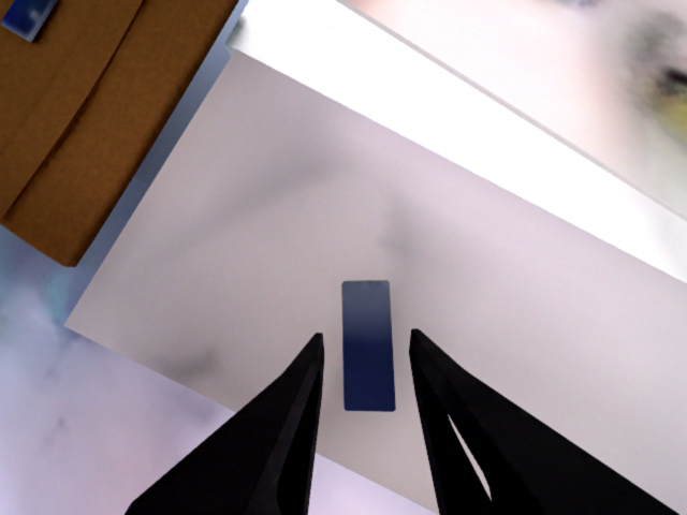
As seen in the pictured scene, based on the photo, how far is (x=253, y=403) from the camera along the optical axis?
64 mm

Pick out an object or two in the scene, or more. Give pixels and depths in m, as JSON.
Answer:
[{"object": "blue rectangular slab", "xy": [370, 306], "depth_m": 0.118}]

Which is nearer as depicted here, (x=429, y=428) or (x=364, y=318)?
(x=429, y=428)

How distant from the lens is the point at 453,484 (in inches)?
3.00

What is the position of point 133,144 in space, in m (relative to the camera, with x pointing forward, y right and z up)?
(0.144, -0.117, 0.063)

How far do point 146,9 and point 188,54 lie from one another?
39 mm

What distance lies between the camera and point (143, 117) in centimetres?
14.4

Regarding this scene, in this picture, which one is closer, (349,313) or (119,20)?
(349,313)

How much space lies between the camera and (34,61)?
0.153m

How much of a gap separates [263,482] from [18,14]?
276mm

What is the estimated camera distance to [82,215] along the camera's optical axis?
0.143 meters

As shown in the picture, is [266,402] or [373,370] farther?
[373,370]

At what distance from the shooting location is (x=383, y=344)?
0.117m

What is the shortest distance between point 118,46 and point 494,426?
0.241m

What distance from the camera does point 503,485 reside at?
0.045m

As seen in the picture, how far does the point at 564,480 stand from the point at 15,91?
11.34 inches

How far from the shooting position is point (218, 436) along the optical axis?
5.4cm

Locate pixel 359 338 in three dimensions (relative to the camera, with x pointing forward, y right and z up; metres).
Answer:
(0.118, 0.007, -0.037)
